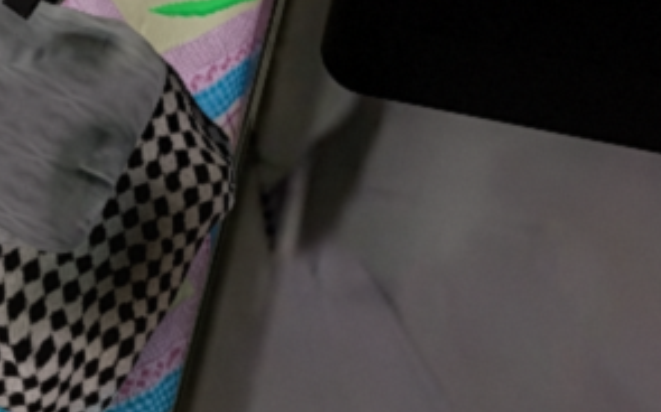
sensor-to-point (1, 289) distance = 1.51 metres
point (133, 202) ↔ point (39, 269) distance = 0.11 metres
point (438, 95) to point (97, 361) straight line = 0.92 metres
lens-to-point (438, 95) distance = 2.32 metres
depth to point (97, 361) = 1.53 metres
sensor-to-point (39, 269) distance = 1.53 metres
